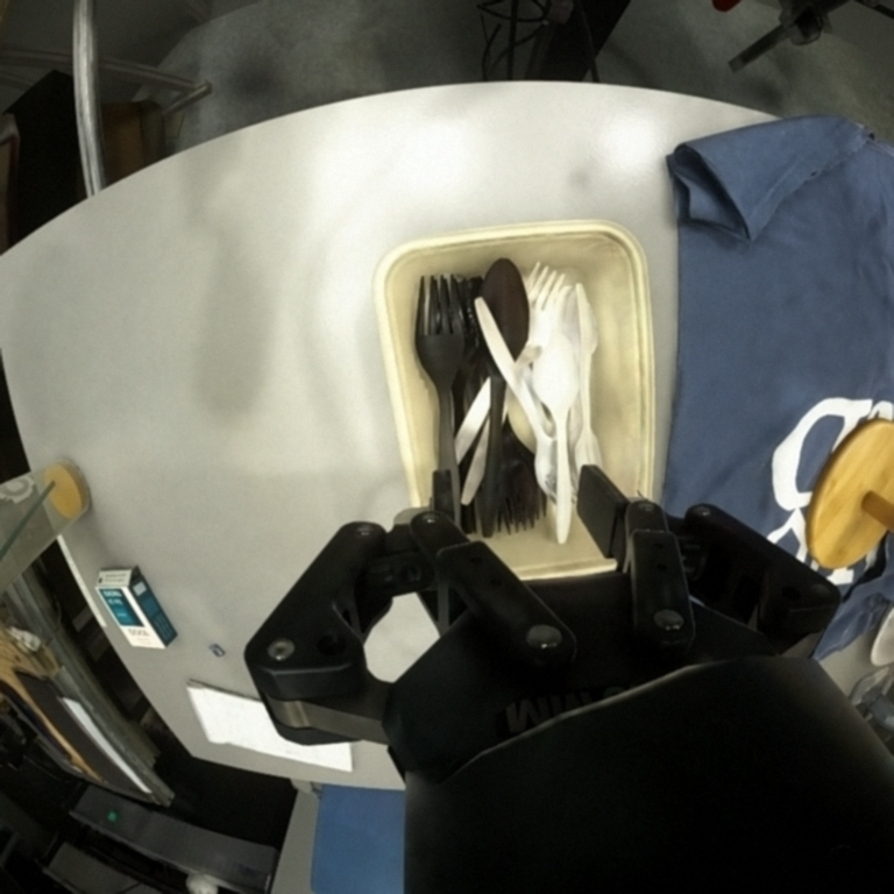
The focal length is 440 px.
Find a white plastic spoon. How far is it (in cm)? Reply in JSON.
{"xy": [557, 369], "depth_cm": 26.1}
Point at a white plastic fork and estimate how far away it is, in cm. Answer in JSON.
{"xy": [537, 314], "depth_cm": 25.5}
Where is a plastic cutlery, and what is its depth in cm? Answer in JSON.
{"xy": [474, 339], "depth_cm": 24.8}
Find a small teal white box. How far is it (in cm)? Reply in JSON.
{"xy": [147, 626], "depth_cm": 36.4}
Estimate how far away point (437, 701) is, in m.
0.065
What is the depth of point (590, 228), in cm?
20.3
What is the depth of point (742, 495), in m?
0.304
